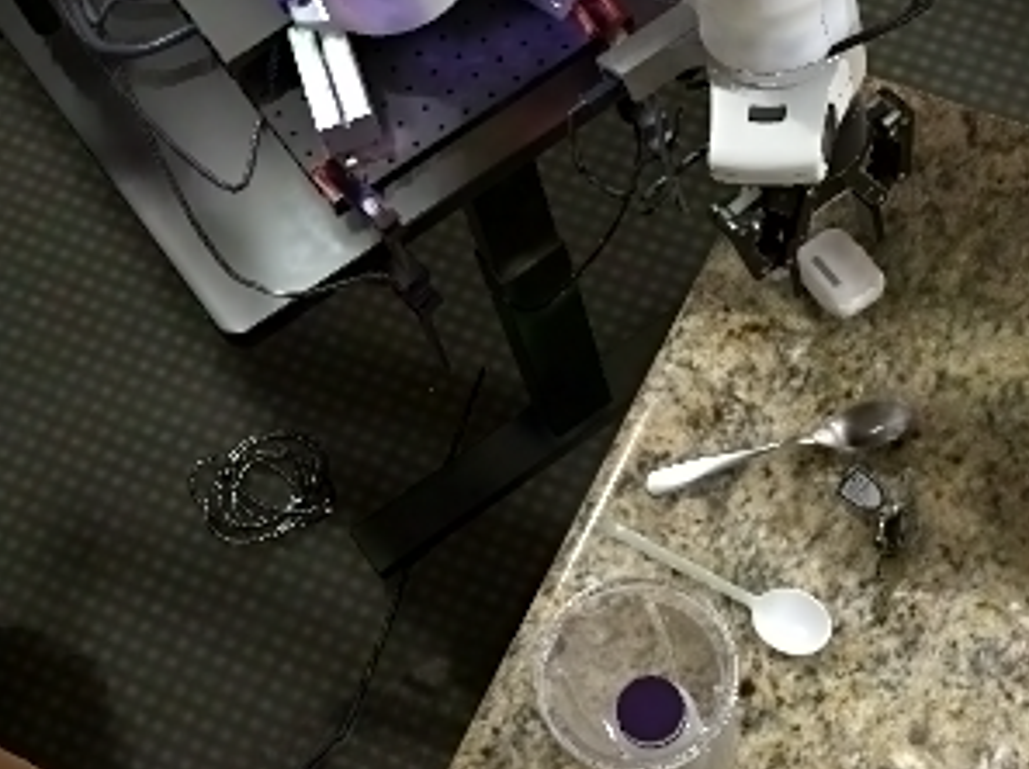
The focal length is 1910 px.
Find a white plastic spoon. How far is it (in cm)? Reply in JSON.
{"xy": [795, 628], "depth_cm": 117.4}
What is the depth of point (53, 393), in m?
2.428
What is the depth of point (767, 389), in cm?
124.1
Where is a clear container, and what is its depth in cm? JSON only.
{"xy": [583, 680], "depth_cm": 107.0}
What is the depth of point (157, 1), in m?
1.701
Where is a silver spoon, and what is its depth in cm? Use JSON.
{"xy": [867, 434], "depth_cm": 121.8}
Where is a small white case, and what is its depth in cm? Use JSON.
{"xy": [836, 254], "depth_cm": 125.0}
